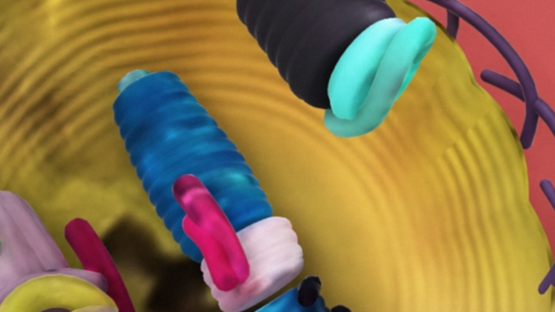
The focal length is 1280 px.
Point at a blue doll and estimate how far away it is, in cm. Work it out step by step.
Position in the image: (242, 246)
Endpoints: (156, 213), (242, 155)
Apparent size = sqrt((242 - 156)**2 + (213 - 155)**2) = 104 px
True size ~ 3.0 cm
Distance from the camera = focal length * true size / apparent size = 1280 * 3.0 / 104 = 36.9 cm
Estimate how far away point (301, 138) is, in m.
0.399
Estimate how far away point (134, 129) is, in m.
0.372
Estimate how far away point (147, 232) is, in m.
0.387
